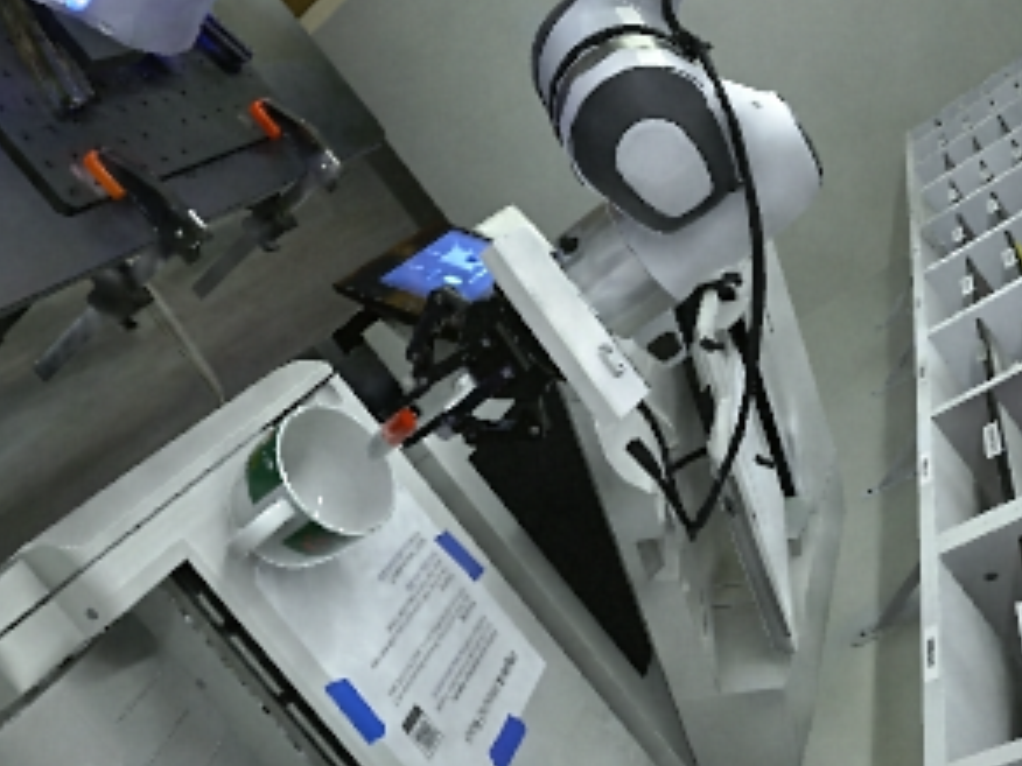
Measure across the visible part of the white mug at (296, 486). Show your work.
Physical size ≈ 13.5 cm
Edge pixels: (231, 486), (394, 486)
Apparent size = 394 − 231 = 163 px
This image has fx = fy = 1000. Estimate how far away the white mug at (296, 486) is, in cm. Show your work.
Distance from the camera = focal length × physical size ÷ apparent size = 1000 × 13.5 ÷ 163 = 82.8 cm
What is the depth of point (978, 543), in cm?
81.2
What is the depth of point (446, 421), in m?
0.722
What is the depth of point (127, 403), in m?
2.037
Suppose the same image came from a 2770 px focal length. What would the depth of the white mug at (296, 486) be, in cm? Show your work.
Distance from the camera = focal length × physical size ÷ apparent size = 2770 × 13.5 ÷ 163 = 229.4 cm
